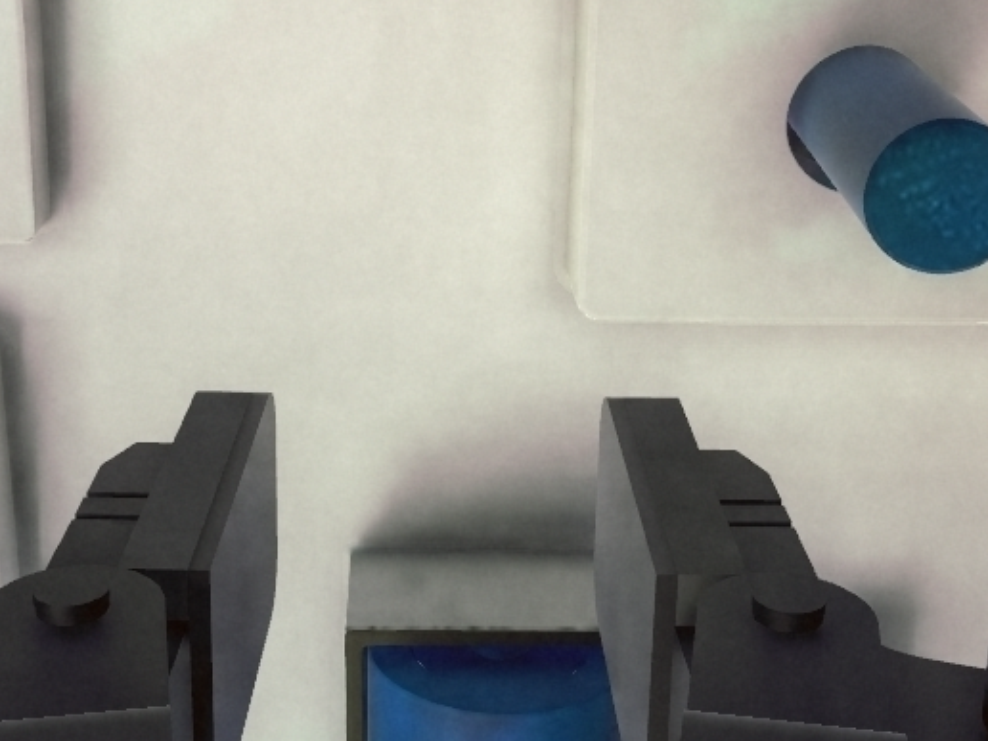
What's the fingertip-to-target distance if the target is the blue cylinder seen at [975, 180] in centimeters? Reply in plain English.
Straight-line range from the fingertips to the blue cylinder seen at [975, 180]: 6.0 centimetres.
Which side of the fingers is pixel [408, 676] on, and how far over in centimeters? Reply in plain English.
The left/right gap between the gripper fingers and pixel [408, 676] measures 0.4 centimetres to the left.
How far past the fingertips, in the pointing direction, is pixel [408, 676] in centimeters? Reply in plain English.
The remaining forward travel before the fingers are even with pixel [408, 676] is 3.9 centimetres.
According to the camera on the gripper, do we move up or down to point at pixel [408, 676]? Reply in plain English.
To aim directly at pixel [408, 676], the end effector must shift, in its own camera frame, down.
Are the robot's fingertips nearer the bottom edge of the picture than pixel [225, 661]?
No.
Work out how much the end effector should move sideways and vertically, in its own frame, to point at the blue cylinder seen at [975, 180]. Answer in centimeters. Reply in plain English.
The alignment correction needed for the blue cylinder seen at [975, 180] in the gripper's own frame is 5.1 centimetres to the right and 2.7 centimetres up.
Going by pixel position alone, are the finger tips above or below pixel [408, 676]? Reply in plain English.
In the picture, the finger tips are above pixel [408, 676].
